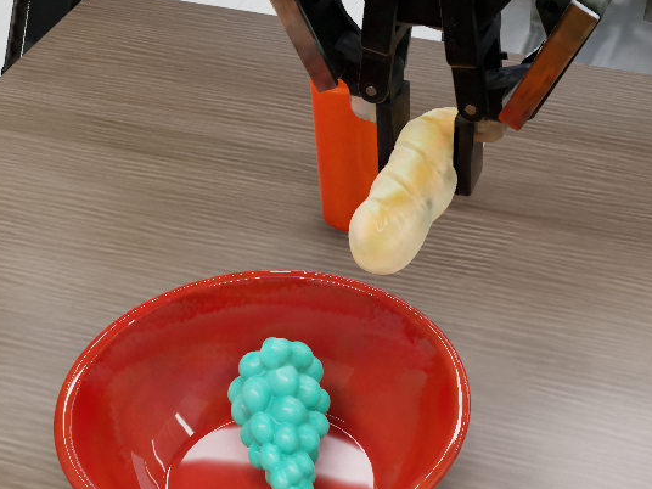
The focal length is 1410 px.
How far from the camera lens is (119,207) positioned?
74.1cm

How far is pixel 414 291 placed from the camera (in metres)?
0.68

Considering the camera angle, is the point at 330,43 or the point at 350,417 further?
the point at 350,417

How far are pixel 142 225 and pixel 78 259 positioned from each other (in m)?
0.04

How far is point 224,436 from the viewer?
0.60 metres

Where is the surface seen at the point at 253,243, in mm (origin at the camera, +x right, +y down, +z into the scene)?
(-36, 0, 711)

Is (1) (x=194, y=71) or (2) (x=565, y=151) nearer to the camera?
(2) (x=565, y=151)

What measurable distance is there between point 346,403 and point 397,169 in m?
0.11

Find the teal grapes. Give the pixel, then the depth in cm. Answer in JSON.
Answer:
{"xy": [298, 408], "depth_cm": 56.3}

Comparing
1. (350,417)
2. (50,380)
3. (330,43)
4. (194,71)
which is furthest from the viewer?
(194,71)

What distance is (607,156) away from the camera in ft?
2.49

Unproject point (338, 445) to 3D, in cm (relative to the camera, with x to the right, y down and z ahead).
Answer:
(0.5, 8.5, 58.9)

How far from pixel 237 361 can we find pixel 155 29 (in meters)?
0.34

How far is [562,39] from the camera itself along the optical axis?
50.2cm

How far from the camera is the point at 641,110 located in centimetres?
79.4

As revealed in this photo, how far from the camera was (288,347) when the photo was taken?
0.57 metres

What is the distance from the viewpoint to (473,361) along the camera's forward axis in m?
0.63

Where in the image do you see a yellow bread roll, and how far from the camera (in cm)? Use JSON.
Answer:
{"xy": [402, 200], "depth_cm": 53.4}

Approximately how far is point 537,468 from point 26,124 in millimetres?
380
